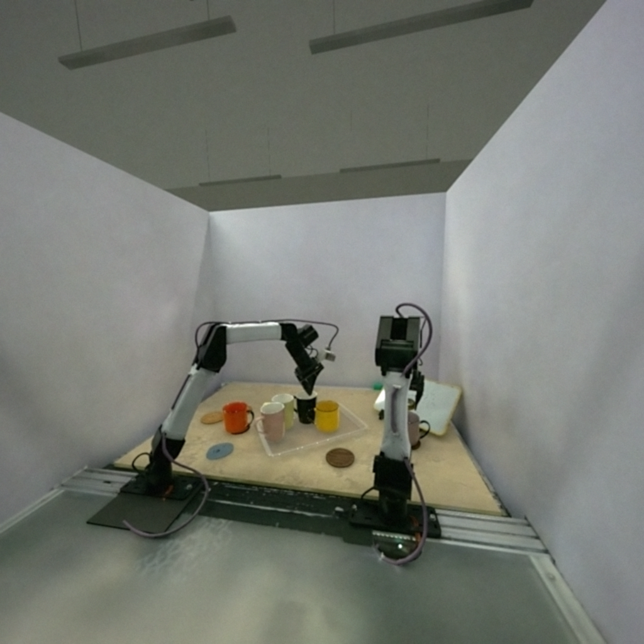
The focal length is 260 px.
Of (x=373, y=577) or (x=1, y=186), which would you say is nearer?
(x=373, y=577)

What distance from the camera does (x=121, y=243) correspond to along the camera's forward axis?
0.91m

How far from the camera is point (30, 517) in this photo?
618 millimetres

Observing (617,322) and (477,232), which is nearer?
(617,322)

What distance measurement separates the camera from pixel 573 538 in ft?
1.51

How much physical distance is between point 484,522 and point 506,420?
0.24 metres

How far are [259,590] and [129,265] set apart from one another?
102.0 centimetres

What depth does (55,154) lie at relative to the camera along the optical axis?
0.72 meters

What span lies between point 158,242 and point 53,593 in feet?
3.40

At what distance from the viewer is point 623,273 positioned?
0.37 meters

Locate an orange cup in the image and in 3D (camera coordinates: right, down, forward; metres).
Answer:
(231, 419), at (-0.332, 0.358, 0.953)

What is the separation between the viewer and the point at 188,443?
0.91 m

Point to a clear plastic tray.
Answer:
(307,437)

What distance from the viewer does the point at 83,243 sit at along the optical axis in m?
0.79

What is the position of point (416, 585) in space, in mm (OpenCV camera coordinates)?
(169, 470, 461)

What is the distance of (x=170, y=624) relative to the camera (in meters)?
0.41

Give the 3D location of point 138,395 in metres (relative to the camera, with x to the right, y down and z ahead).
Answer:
(-0.693, 0.279, 0.979)

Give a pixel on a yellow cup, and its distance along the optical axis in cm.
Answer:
[323, 407], 102.7 cm

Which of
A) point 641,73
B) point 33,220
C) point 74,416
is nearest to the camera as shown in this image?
point 641,73

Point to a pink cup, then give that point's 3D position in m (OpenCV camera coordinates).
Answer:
(271, 427), at (-0.173, 0.362, 0.883)

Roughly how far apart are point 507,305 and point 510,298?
0.02 m
